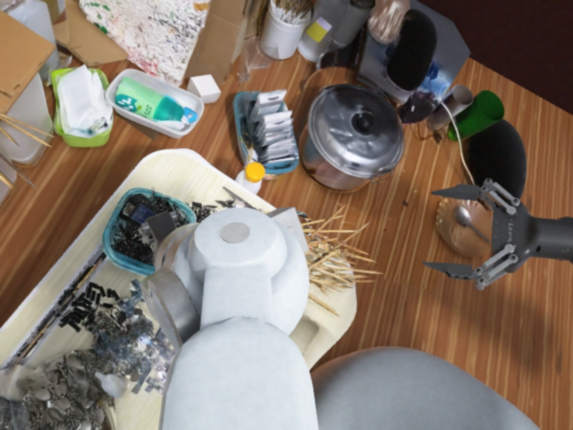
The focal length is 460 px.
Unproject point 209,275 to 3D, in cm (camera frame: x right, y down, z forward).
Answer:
(-4.5, 3.6, 27.0)

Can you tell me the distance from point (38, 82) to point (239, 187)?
15.90 inches

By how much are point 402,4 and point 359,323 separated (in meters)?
0.897

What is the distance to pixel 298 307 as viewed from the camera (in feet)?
0.988

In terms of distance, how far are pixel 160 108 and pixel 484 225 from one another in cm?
88.1

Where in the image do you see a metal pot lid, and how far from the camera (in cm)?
(365, 144), 102.2 cm

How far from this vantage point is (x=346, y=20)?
1244 mm

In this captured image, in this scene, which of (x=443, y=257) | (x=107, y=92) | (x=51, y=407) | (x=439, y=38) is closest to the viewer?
(x=51, y=407)

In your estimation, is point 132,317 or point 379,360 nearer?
point 132,317

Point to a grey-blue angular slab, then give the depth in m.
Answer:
[432, 42], 1.278 m

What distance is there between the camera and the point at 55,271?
0.638m

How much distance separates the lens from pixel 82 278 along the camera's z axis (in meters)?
0.646

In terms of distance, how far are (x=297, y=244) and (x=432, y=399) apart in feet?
1.848

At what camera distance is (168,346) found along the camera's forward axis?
64.4 cm

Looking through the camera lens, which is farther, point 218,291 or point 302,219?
point 302,219

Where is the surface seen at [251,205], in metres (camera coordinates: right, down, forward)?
(-0.057, -0.015, 0.762)

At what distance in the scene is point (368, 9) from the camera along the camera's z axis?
1.212 m

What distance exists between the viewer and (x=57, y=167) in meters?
0.961

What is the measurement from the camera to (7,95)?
643mm
